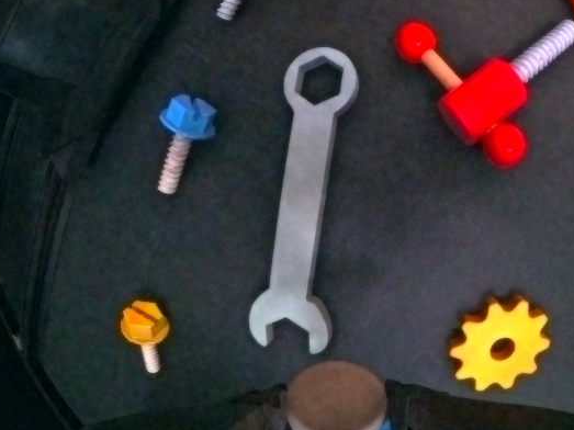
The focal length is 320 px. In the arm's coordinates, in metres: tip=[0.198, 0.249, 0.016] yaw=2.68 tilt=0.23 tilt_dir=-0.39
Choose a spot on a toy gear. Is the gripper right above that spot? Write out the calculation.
Toy gear: pixel (474, 342)
Spot straight below the gripper: (360, 330)
Gap right in the image ~ 0.058 m
Gap up in the image ~ -0.002 m
Image right, in the arm's axes = (cos(yaw), sin(yaw)) = (cos(2.68), sin(2.68)) = (-0.895, 0.445)
Image up, in the arm's axes = (-sin(yaw), cos(yaw)) = (-0.445, -0.895)
Move = gap right * image right + gap up * image up = 0.058 * (-0.895, 0.445) + (-0.002) * (-0.445, -0.895) = (-0.051, 0.028) m
New position = tip + move = (0.198, 0.249) + (-0.051, 0.028) = (0.147, 0.277) m
Distance to move = sqrt((-0.051)**2 + 0.028**2) = 0.058 m
Lined up (within 0.02 m)? 0.058 >= 0.02, so no
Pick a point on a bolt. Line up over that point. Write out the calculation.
Bolt: pixel (146, 326)
Spot straight below the gripper: (360, 330)
Gap right in the image ~ -0.125 m
Gap up in the image ~ -0.012 m
Image right, in the arm's axes = (cos(yaw), sin(yaw)) = (cos(2.68), sin(2.68)) = (-0.895, 0.445)
Image up, in the arm's axes = (-sin(yaw), cos(yaw)) = (-0.445, -0.895)
Move = gap right * image right + gap up * image up = -0.125 * (-0.895, 0.445) + (-0.012) * (-0.445, -0.895) = (0.117, -0.045) m
New position = tip + move = (0.198, 0.249) + (0.117, -0.045) = (0.315, 0.204) m
Distance to move = sqrt(0.117**2 + (-0.045)**2) = 0.125 m
Already lined up (within 0.02 m)? 0.125 >= 0.02, so no
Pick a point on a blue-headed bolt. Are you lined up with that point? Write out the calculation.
Blue-headed bolt: pixel (181, 117)
Spot straight below the gripper: (360, 330)
Gap right in the image ~ -0.088 m
Gap up in the image ~ 0.110 m
Image right, in the arm's axes = (cos(yaw), sin(yaw)) = (cos(2.68), sin(2.68)) = (-0.895, 0.445)
Image up, in the arm's axes = (-sin(yaw), cos(yaw)) = (-0.445, -0.895)
Move = gap right * image right + gap up * image up = -0.088 * (-0.895, 0.445) + 0.110 * (-0.445, -0.895) = (0.030, -0.138) m
New position = tip + move = (0.198, 0.249) + (0.030, -0.138) = (0.228, 0.111) m
Distance to move = sqrt(0.030**2 + (-0.138)**2) = 0.141 m
Lined up (within 0.02 m)? 0.141 >= 0.02, so no
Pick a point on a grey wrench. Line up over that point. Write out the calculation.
Grey wrench: pixel (296, 201)
Spot straight below the gripper: (360, 330)
Gap right in the image ~ -0.031 m
Gap up in the image ~ 0.068 m
Image right, in the arm's axes = (cos(yaw), sin(yaw)) = (cos(2.68), sin(2.68)) = (-0.895, 0.445)
Image up, in the arm's axes = (-sin(yaw), cos(yaw)) = (-0.445, -0.895)
Move = gap right * image right + gap up * image up = -0.031 * (-0.895, 0.445) + 0.068 * (-0.445, -0.895) = (-0.003, -0.075) m
New position = tip + move = (0.198, 0.249) + (-0.003, -0.075) = (0.195, 0.174) m
Distance to move = sqrt((-0.003)**2 + (-0.075)**2) = 0.075 m
Already lined up (within 0.02 m)? 0.075 >= 0.02, so no
